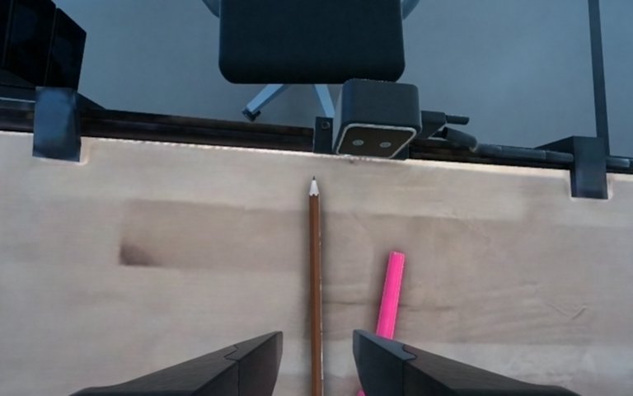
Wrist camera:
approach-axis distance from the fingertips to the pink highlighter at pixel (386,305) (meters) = 0.043
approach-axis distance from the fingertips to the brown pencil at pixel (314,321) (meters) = 0.040
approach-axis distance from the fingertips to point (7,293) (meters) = 0.036
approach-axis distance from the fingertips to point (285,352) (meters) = 0.046
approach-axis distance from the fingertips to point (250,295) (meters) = 0.046
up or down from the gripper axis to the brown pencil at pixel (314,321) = down
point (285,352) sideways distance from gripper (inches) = left by 0.9
